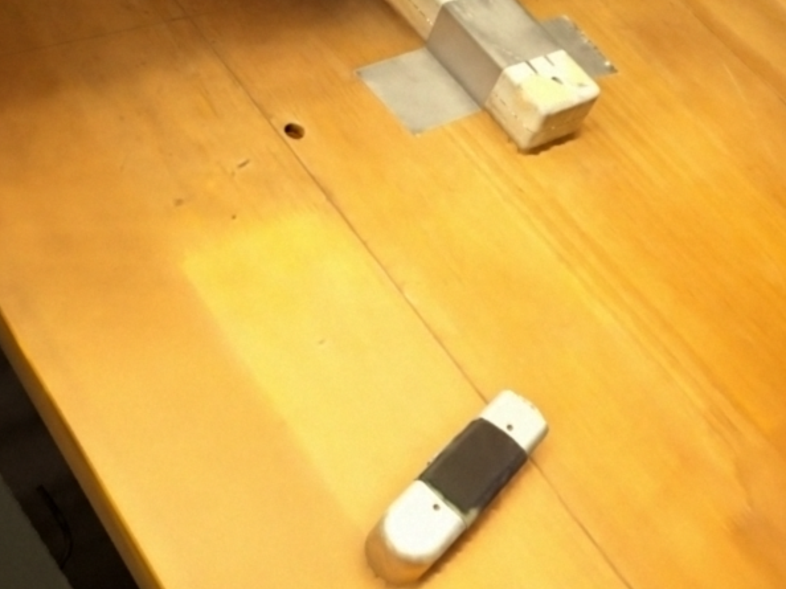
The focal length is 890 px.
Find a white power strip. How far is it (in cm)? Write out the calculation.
Position in the image: (565, 97)
Opposite edges: (505, 132), (576, 64)
Size in pixels = √((576 - 505)² + (132 - 64)²) = 98 px
True size ≈ 4.8 cm
Depth = focal length × true size / size in pixels = 890 × 4.8 / 98 = 43.6 cm
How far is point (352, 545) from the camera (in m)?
0.303
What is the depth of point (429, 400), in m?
0.342
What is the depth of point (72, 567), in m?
1.010
